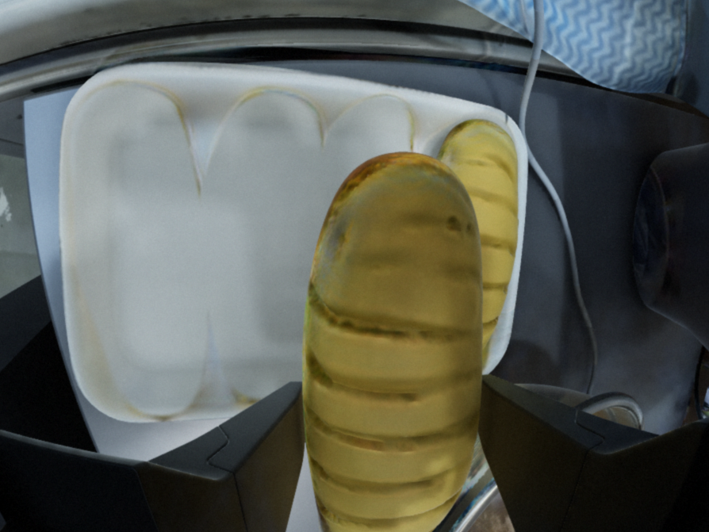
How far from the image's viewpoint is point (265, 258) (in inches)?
7.02

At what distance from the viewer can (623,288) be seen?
29.4cm

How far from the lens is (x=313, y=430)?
0.294 ft

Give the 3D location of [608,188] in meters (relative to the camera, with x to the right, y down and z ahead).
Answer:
(0.192, -0.058, 0.266)

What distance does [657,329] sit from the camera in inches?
13.20

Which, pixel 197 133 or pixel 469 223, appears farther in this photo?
pixel 197 133

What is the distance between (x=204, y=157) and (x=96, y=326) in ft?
0.278

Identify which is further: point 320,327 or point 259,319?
point 259,319

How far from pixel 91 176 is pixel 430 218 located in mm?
133

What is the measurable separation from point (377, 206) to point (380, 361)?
0.031m

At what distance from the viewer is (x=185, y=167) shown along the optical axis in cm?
15.9

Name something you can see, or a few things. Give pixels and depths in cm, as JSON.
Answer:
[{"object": "pastry", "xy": [358, 332], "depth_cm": 8.1}]

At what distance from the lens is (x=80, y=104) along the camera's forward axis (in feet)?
0.406

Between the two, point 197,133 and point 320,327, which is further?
point 197,133

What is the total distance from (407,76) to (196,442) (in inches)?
7.46

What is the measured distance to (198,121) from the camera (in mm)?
156

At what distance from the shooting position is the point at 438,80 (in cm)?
19.9

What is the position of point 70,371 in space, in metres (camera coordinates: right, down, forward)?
(-0.132, 0.049, 0.156)
